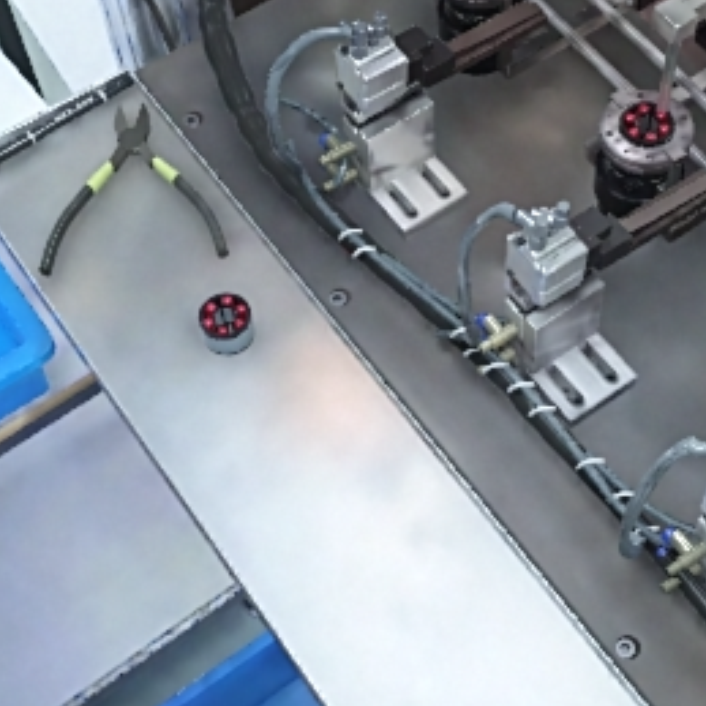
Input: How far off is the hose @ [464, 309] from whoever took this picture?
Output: 88.2 centimeters.
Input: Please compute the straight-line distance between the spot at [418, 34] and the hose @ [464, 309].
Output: 19.1 centimeters.
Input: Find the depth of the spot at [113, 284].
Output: 102.8 centimeters.
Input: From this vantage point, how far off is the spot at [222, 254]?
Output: 102.6 centimeters.
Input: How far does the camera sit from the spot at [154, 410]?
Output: 97.6 centimeters.
